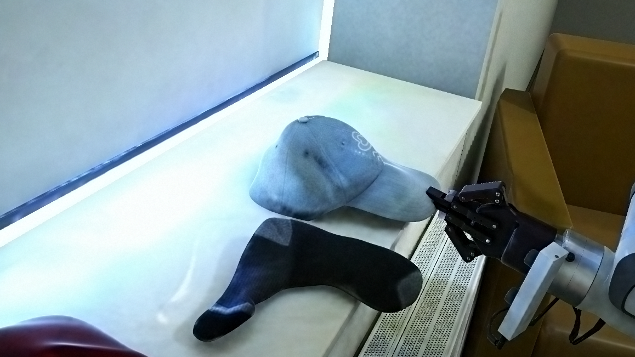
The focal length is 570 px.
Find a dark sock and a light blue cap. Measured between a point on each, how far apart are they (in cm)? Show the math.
Dark sock: pixel (275, 263), depth ≈ 67.3 cm
Light blue cap: pixel (300, 174), depth ≈ 78.5 cm
Difference across the image ≈ 9.5 cm
Depth difference = 78.5 - 67.3 = 11.2 cm
Distance = √(difference across the image² + depth difference²) = √(9.5² + 11.2²) = 14.7 cm
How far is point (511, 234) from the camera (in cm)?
75.3
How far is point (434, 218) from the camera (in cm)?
113.5
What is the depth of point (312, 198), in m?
0.784
